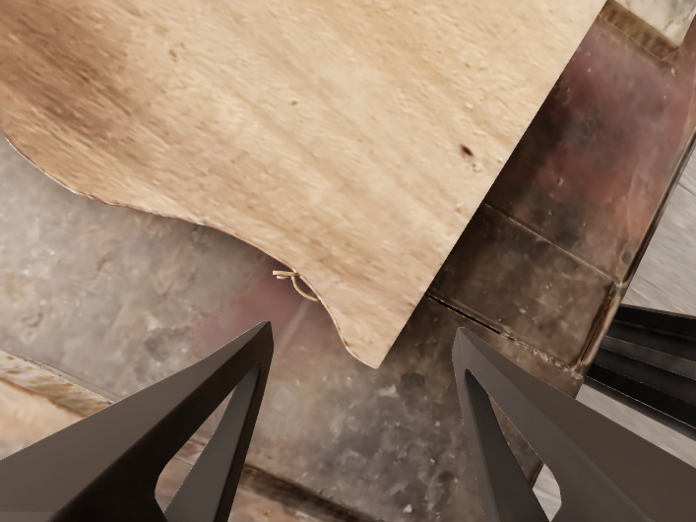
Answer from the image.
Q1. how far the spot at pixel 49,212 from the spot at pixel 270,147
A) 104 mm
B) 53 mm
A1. A) 104 mm

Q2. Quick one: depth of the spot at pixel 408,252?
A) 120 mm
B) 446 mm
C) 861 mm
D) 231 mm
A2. A) 120 mm

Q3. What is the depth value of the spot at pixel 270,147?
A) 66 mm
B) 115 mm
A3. B) 115 mm

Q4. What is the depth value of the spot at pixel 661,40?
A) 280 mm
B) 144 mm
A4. B) 144 mm

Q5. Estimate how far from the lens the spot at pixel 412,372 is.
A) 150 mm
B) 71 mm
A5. A) 150 mm

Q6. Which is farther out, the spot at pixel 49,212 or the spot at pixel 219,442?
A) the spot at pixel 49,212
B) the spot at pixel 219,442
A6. A) the spot at pixel 49,212

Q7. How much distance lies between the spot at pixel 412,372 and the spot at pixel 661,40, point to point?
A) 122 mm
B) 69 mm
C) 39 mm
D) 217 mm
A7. D) 217 mm

